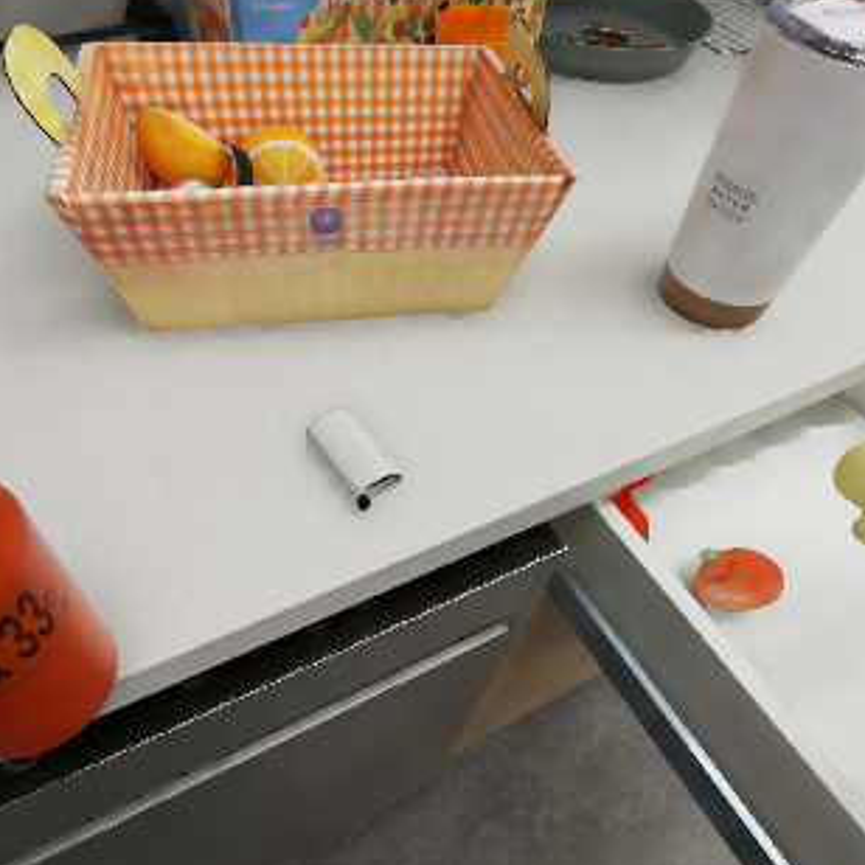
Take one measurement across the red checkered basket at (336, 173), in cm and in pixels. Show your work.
Physical span ≈ 26.3 cm
Edges: (48, 180), (572, 168)
Span in the image = √((572 − 48)² + (180 − 168)²) = 524 px
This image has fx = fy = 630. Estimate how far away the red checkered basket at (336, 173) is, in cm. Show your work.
Depth = focal length × physical span / span in the image = 630 × 26.3 / 524 = 31.6 cm
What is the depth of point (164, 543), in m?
0.30
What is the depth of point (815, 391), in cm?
41.5
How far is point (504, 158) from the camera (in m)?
0.39
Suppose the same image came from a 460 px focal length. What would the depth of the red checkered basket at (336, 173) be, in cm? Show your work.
Depth = focal length × physical span / span in the image = 460 × 26.3 / 524 = 23.1 cm
